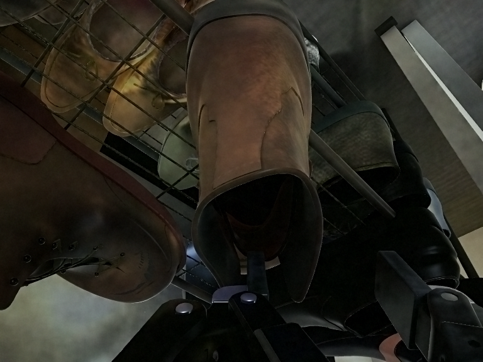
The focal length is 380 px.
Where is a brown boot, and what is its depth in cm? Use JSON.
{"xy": [256, 53], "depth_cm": 20.8}
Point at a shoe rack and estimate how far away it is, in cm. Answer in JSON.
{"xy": [179, 19], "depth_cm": 27.0}
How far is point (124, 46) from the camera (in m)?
0.474
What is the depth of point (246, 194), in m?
0.379
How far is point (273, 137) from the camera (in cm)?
16.7
